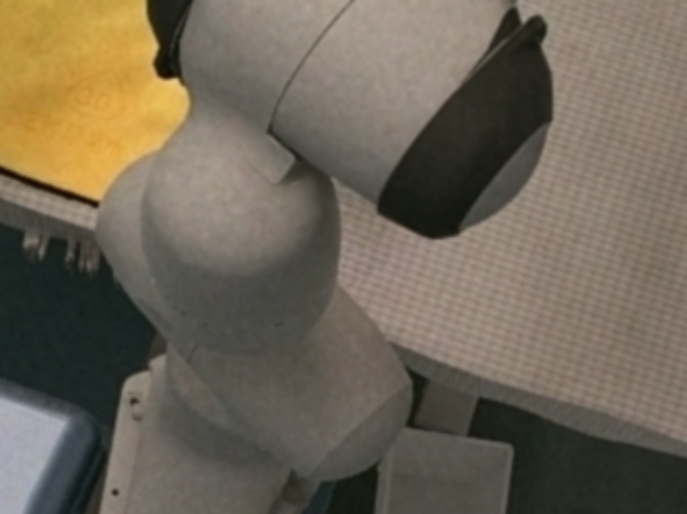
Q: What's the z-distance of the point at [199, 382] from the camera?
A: 1.17 metres
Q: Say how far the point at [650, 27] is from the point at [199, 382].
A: 0.67 metres
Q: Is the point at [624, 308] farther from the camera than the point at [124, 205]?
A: yep
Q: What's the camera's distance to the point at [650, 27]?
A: 1.60 metres
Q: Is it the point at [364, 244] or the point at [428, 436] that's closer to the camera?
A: the point at [364, 244]
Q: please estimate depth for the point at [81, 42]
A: 1.52 metres
